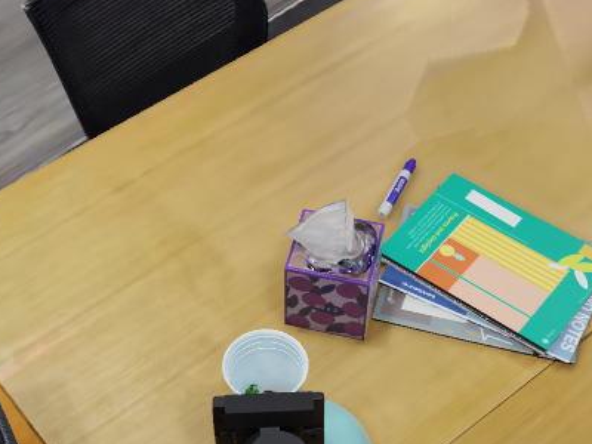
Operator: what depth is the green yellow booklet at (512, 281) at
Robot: ~152 cm
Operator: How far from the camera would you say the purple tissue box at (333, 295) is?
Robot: ~142 cm
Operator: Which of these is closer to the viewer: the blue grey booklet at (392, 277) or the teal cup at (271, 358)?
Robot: the teal cup
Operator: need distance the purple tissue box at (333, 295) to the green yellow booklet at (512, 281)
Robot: ~28 cm
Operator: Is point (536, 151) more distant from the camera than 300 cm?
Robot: no
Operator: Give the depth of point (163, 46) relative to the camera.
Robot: ~192 cm
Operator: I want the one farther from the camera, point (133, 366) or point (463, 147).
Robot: point (463, 147)
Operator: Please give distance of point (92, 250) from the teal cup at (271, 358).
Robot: ~44 cm
